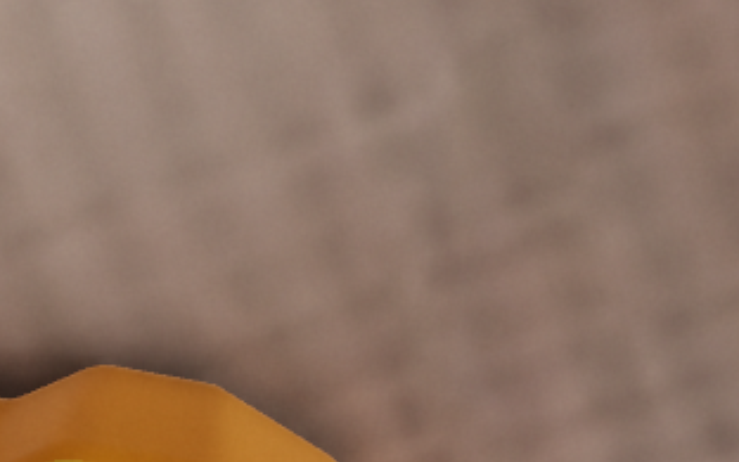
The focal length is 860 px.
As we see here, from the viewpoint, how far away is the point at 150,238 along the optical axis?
0.100 meters

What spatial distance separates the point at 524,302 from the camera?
110 mm

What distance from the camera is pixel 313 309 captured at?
10.5cm

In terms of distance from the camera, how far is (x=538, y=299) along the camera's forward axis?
11.0cm

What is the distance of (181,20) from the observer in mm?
97

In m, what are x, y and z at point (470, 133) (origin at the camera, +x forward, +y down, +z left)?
(0.105, -0.012, -0.011)

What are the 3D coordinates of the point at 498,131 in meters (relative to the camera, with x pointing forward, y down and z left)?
(0.106, -0.012, -0.014)

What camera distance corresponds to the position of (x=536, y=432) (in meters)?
0.113

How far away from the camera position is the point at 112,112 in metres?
0.097

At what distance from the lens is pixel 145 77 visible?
97 millimetres

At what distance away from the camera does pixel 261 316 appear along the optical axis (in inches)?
4.09
